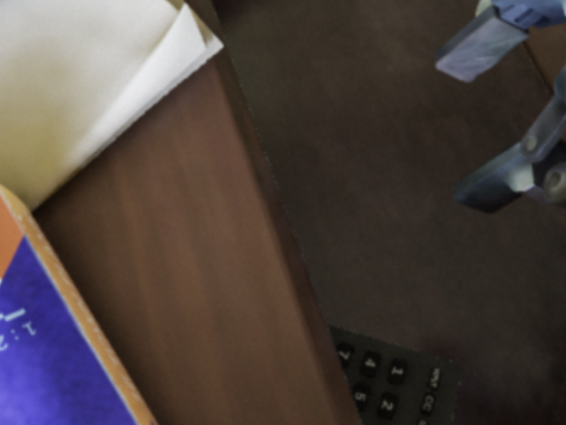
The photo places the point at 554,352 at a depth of 0.541 meters.
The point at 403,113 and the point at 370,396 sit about 0.290 meters from each other.
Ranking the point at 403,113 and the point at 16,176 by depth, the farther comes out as the point at 403,113.
